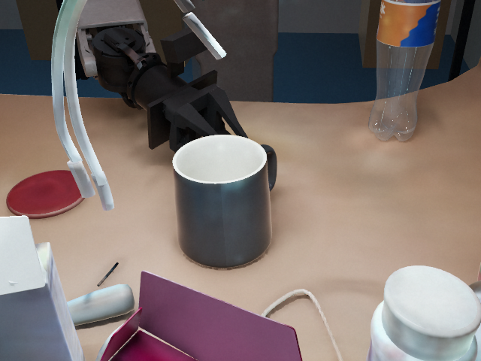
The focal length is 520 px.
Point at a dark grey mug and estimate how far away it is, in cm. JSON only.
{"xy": [222, 204], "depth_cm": 45.6}
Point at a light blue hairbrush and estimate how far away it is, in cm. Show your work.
Position in the image: (98, 301)
Edge pixels: (97, 290), (105, 318)
Apparent span = √((105 - 97)² + (318 - 290)²) = 29 px
True span ≈ 2.5 cm
Depth = focal length × true span / apparent span = 520 × 2.5 / 29 = 44.8 cm
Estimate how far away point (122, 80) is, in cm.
65.4
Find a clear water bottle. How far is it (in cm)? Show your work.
Position in the image: (397, 68)
Edge pixels: (376, 65), (424, 72)
Apparent span = √((424 - 376)² + (72 - 65)²) = 49 px
True span ≈ 5.8 cm
Depth = focal length × true span / apparent span = 520 × 5.8 / 49 = 61.6 cm
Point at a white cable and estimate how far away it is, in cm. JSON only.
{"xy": [310, 295], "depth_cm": 45.5}
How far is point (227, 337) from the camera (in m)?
0.242
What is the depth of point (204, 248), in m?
0.486
